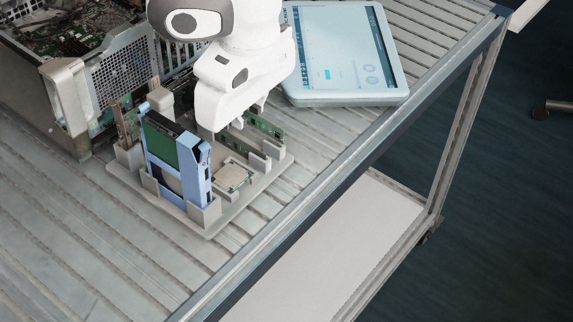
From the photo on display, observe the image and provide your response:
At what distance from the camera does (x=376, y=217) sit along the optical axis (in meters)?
1.771

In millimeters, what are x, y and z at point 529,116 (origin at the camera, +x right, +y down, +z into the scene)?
(935, -171, 2325)

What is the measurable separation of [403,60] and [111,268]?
66.9 centimetres

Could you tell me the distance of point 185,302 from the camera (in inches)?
31.41

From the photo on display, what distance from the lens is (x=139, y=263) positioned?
2.741 feet

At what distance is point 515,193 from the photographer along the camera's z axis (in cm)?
205.4

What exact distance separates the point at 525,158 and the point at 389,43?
1243mm

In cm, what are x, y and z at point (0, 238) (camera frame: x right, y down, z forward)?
(-40.4, 11.0, 85.4)

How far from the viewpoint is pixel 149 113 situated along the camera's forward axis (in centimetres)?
81.4

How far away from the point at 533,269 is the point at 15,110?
5.011ft

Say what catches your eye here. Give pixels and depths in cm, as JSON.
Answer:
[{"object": "green ram", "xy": [261, 122], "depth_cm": 96.0}, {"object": "hard drive", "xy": [170, 145], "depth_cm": 80.0}, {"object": "silver cpu", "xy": [228, 173], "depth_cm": 92.5}]

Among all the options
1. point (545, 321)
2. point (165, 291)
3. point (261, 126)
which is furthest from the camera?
point (545, 321)

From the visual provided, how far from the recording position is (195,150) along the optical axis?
778 mm

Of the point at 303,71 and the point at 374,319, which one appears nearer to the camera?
the point at 303,71

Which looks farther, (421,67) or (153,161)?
(421,67)

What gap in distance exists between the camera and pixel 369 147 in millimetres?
1006

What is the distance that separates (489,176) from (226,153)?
138.5cm

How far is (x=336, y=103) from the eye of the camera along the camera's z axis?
3.443ft
